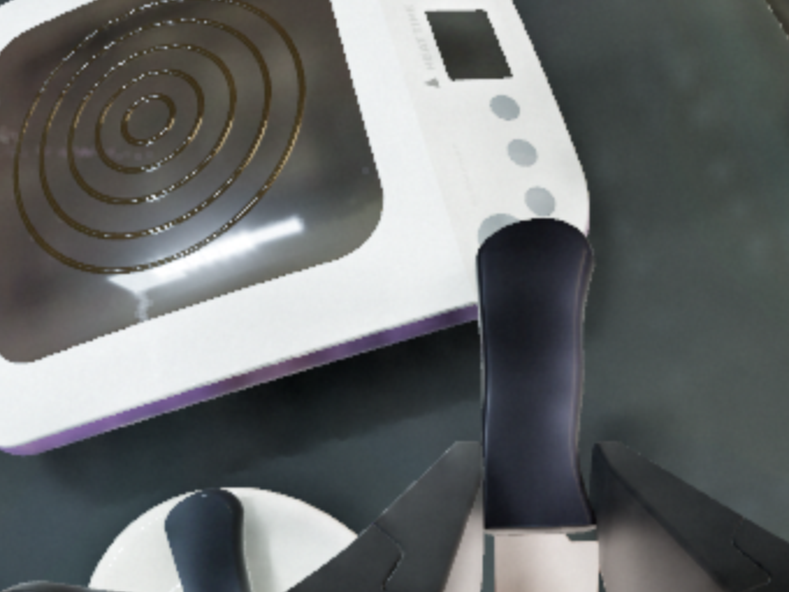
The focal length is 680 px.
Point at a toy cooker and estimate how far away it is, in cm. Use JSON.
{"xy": [189, 235], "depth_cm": 15.3}
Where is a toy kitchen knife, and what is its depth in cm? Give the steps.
Location: (537, 335)
Edges: (494, 580), (598, 579)
Size in pixels = √((598 - 494)² + (580 - 579)²) = 104 px
Actual size ≈ 1.6 cm
Distance from the camera = focal length · actual size / size in pixels = 680 · 1.6 / 104 = 10.5 cm
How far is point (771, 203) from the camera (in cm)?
20.2
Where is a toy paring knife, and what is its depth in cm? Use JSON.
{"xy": [205, 535], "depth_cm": 15.2}
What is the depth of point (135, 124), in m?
0.159
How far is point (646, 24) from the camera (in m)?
0.214
